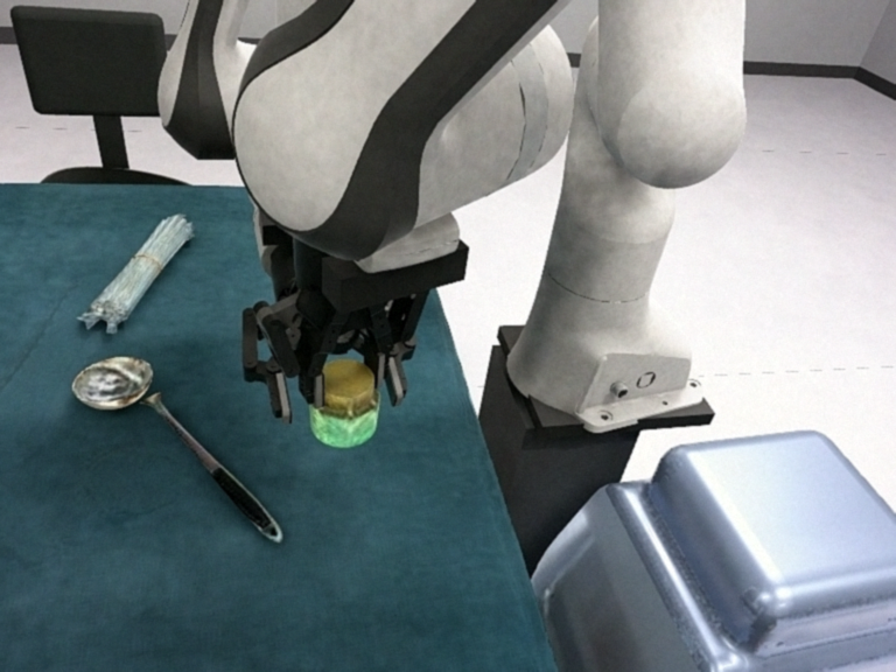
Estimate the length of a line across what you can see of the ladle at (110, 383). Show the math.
Actual size ~ 7.6 cm
Endpoints: (73, 383), (150, 383)
Size in pixels = 150 - 73 = 77 px
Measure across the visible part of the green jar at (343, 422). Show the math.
Actual size ~ 5.8 cm
Endpoints: (311, 430), (377, 414)
Size in pixels = sqrt((377 - 311)**2 + (430 - 414)**2) = 68 px
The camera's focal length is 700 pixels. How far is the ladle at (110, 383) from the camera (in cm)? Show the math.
Distance from the camera = focal length * actual size / size in pixels = 700 * 7.6 / 77 = 69.1 cm
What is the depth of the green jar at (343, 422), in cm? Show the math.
Distance from the camera = focal length * actual size / size in pixels = 700 * 5.8 / 68 = 59.7 cm
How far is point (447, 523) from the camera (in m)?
0.638
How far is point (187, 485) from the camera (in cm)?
63.7
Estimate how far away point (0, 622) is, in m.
0.522
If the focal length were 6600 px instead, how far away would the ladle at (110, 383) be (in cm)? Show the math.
Distance from the camera = focal length * actual size / size in pixels = 6600 * 7.6 / 77 = 651.4 cm
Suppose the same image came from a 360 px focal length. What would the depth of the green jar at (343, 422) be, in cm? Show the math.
Distance from the camera = focal length * actual size / size in pixels = 360 * 5.8 / 68 = 30.7 cm
